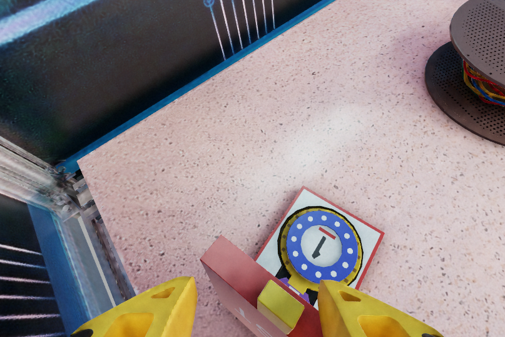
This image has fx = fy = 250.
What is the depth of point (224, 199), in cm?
27.9
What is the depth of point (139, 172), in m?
0.310
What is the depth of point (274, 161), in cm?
29.7
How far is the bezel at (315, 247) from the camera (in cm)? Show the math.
Physical span ≈ 6.1 cm
Edge pixels: (286, 251), (356, 242)
Span in pixels = √((356 − 286)² + (251 − 242)²) = 71 px
Depth = focal length × physical span / span in pixels = 250 × 6.1 / 71 = 21.5 cm
